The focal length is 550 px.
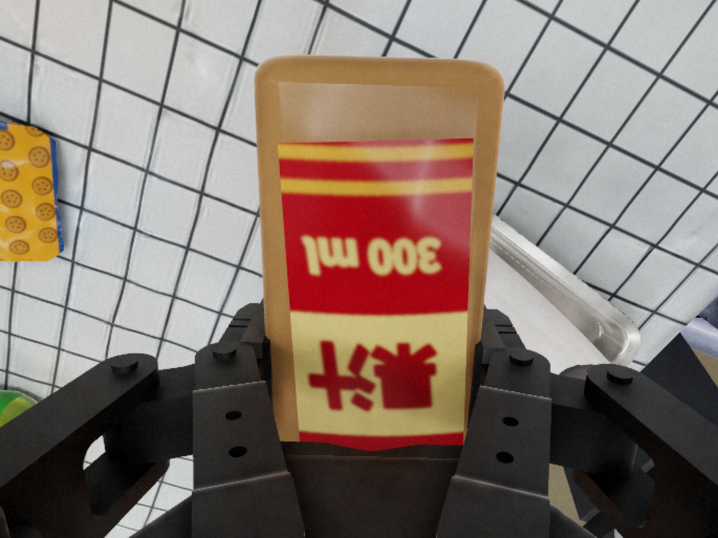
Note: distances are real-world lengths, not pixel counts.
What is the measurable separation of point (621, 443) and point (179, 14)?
31.2cm

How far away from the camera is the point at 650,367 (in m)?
0.600

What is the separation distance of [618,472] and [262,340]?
7.9 centimetres

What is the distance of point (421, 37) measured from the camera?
314 mm

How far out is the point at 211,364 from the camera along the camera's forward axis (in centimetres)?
11.0

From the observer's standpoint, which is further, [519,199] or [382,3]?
[519,199]

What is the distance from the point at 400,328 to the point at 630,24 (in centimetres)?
28.0

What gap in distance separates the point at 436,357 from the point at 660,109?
0.962 feet

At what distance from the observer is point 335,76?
103 millimetres

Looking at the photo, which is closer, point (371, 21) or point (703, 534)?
point (703, 534)

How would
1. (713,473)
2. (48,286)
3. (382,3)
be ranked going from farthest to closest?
(48,286), (382,3), (713,473)

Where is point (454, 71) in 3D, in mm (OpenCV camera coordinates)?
(18, -37, 102)

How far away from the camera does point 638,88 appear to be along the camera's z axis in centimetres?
32.4

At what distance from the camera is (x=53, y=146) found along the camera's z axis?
1.157ft

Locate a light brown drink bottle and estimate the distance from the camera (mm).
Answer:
(391,294), 115 mm

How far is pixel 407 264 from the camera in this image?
0.113m

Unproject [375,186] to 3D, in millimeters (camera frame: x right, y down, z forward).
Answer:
(3, -16, 108)

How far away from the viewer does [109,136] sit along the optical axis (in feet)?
1.163
